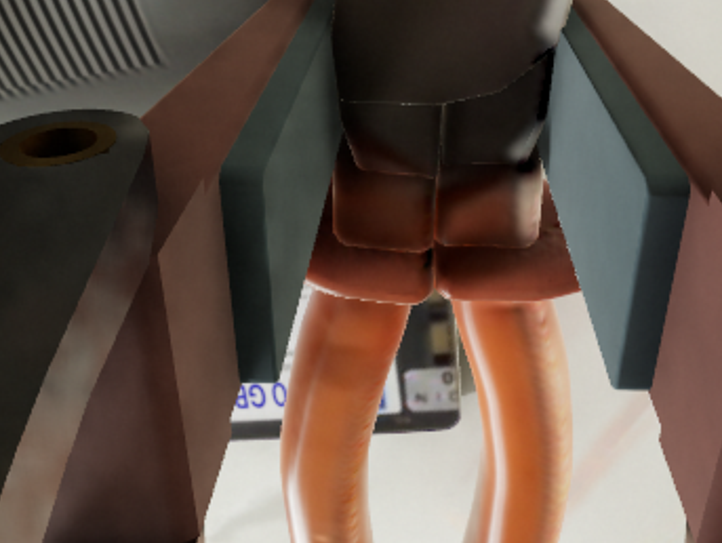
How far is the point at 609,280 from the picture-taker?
0.062 metres

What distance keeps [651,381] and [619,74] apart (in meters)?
0.029

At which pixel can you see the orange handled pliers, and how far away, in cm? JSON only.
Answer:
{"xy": [453, 188], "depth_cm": 9.5}

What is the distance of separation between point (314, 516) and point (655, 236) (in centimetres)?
9.4

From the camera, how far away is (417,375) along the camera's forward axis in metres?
0.184

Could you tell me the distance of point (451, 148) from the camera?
0.309 feet

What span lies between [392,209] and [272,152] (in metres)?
0.042

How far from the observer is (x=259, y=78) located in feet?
0.216

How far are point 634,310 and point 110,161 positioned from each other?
0.038 m

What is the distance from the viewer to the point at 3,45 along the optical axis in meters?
0.128

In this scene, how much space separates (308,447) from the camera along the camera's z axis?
12.3cm

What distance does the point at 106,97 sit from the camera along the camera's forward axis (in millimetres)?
134

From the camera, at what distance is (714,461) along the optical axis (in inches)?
1.88

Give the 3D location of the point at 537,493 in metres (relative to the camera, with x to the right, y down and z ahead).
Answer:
(0.029, 0.035, 0.126)

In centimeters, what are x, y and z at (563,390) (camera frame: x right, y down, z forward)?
(3.1, 1.7, 11.5)
